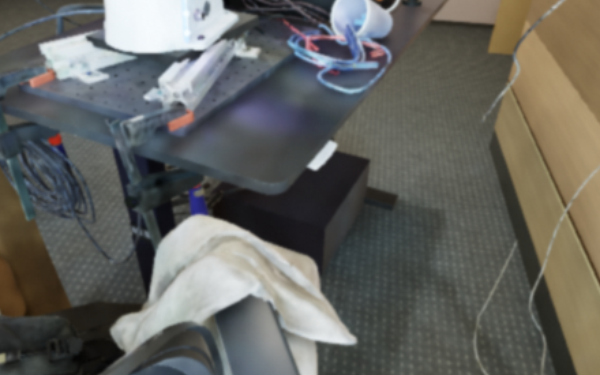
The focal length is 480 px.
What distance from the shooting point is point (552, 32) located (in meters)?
1.438

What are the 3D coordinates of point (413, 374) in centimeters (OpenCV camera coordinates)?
(27.6, 45.2, 114.0)

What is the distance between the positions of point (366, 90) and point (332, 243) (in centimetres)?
67.8

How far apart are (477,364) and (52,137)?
1.056 meters

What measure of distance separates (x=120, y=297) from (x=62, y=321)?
2.235 feet

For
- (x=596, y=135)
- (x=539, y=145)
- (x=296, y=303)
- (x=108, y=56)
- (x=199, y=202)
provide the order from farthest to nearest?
1. (x=539, y=145)
2. (x=596, y=135)
3. (x=108, y=56)
4. (x=199, y=202)
5. (x=296, y=303)

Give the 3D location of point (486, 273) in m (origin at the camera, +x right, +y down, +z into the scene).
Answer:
(0.559, 0.259, 1.420)

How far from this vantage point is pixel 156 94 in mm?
693

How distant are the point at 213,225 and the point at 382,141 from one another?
5.282 ft

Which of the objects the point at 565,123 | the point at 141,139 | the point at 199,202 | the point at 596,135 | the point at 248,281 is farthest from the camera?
the point at 565,123

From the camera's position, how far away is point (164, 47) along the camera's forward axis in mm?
694

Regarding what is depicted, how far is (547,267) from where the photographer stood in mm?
1267

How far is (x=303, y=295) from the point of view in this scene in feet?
1.630

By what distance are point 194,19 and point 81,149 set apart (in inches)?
53.49

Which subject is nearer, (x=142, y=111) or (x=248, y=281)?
(x=248, y=281)

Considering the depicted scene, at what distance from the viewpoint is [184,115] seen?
63.8cm

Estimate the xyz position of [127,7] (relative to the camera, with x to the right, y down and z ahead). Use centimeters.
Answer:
(-23.4, -24.4, 66.8)

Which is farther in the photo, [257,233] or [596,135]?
[257,233]

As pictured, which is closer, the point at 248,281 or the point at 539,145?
the point at 248,281

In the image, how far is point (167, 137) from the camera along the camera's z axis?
2.076 ft

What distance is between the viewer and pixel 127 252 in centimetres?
142.4

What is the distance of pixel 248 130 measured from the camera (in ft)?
2.142

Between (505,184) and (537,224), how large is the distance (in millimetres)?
384
